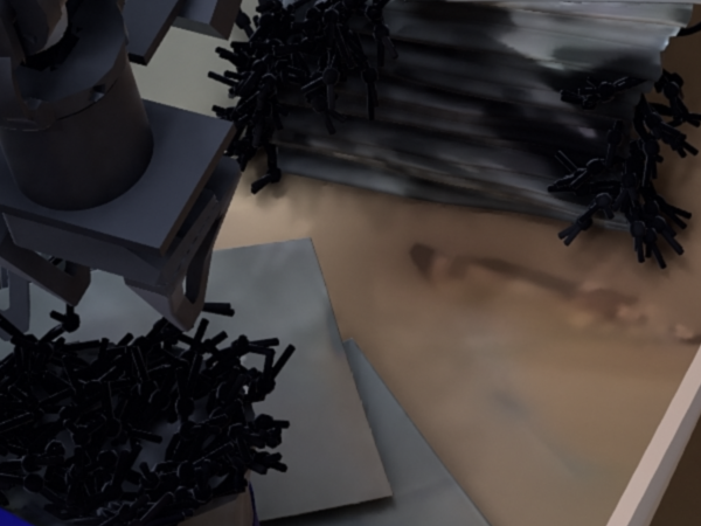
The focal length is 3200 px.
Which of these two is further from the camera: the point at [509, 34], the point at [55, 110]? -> The point at [509, 34].
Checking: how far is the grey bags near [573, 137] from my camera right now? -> 1.63 m.
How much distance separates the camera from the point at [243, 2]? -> 1.74 m.
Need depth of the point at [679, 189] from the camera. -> 1.68 m.
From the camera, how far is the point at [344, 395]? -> 1.56 m.
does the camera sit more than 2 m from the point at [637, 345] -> Nope.
